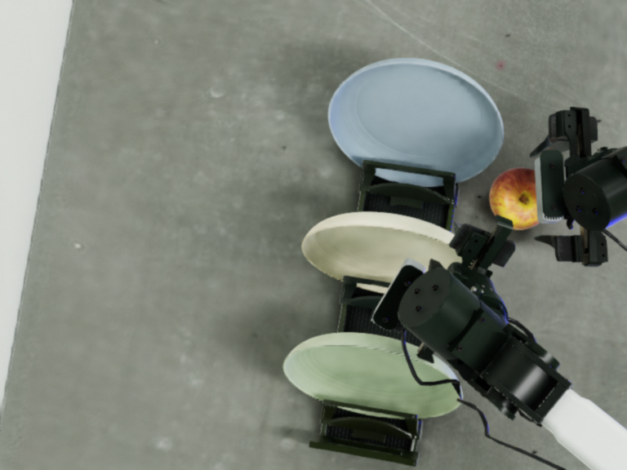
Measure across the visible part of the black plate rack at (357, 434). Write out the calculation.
Real span ≈ 11.2 cm
Opposite edges: (320, 423), (417, 440)
Apparent span = √((417 - 320)² + (440 - 423)²) = 98 px
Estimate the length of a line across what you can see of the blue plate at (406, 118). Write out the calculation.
Real span ≈ 19.5 cm
Opposite edges: (329, 103), (503, 131)
Apparent span = √((503 - 329)² + (131 - 103)²) = 176 px
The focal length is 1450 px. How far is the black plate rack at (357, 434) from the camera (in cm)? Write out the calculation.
Depth = focal length · real span / apparent span = 1450 · 11.2 / 98 = 165.7 cm
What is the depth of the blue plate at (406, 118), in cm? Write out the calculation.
Depth = focal length · real span / apparent span = 1450 · 19.5 / 176 = 160.7 cm
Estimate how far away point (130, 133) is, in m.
1.736
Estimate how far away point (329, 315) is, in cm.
168.2
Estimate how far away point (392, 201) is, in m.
1.676
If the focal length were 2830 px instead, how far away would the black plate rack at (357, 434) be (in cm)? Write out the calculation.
Depth = focal length · real span / apparent span = 2830 · 11.2 / 98 = 323.4 cm
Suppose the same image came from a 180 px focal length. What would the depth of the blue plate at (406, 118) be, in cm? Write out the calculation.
Depth = focal length · real span / apparent span = 180 · 19.5 / 176 = 19.9 cm
